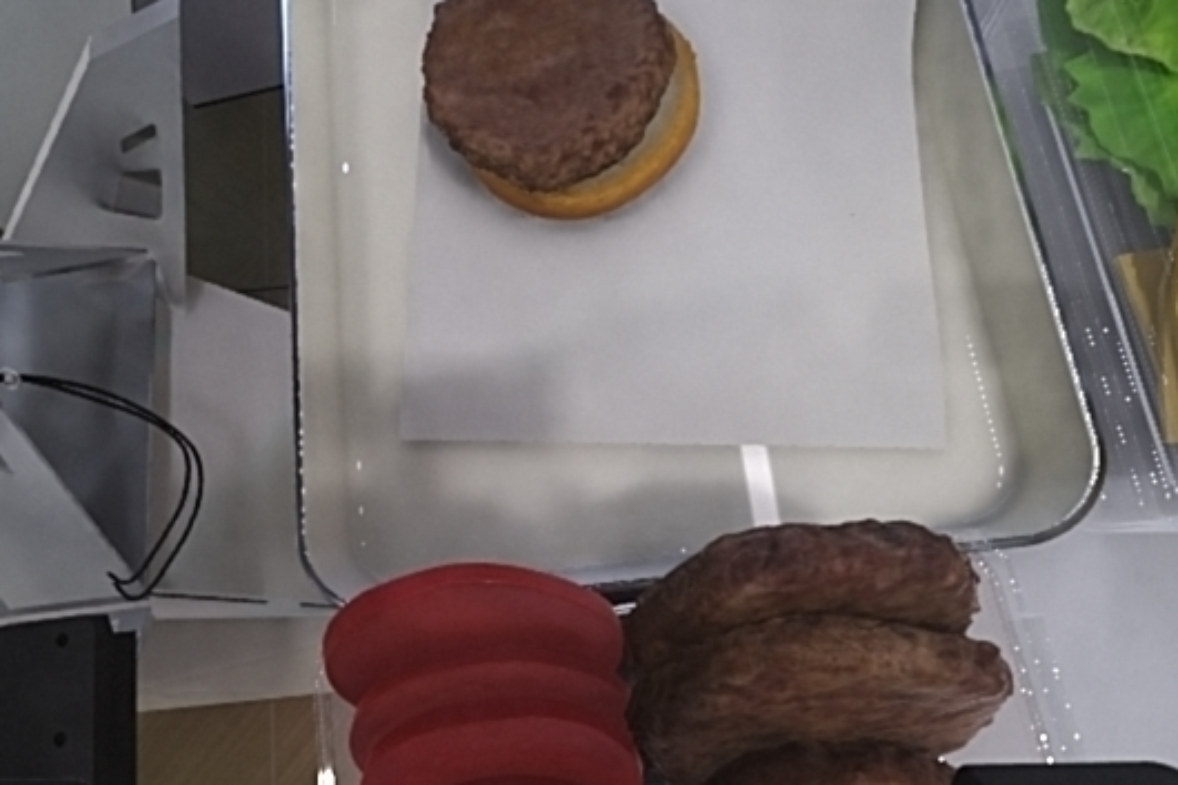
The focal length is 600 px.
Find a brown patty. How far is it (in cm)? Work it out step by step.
Position in the image: (676, 706)
Opposite edges: (626, 721), (1008, 667)
Size in the image = √((1008 - 626)² + (721 - 667)²) = 386 px
Actual size ≈ 9.0 cm
Depth = focal length · actual size / size in the image = 600 · 9.0 / 386 = 14.0 cm
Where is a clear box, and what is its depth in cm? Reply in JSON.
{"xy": [1143, 392], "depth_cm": 16.3}
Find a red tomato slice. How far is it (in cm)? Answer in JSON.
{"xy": [594, 748], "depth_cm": 16.3}
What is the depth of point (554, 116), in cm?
20.9
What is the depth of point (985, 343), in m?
0.21
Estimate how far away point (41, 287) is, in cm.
53.4
